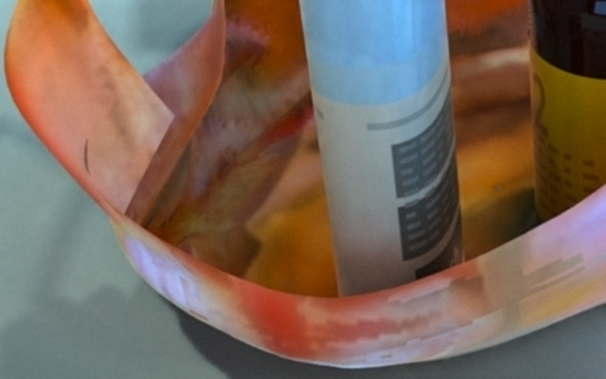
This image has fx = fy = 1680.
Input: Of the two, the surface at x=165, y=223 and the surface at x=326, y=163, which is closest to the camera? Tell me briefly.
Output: The surface at x=326, y=163, it seems.
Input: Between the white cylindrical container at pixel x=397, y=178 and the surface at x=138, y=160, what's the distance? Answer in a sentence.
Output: My estimate is 7.2 cm.
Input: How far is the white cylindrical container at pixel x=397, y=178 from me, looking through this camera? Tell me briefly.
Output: 40.5 cm or so.
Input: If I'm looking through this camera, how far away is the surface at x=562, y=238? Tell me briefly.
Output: Estimated at 39.5 cm.
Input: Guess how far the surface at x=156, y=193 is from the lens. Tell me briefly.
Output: Around 46.9 cm.
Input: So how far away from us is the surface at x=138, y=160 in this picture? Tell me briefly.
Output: Around 43.5 cm.
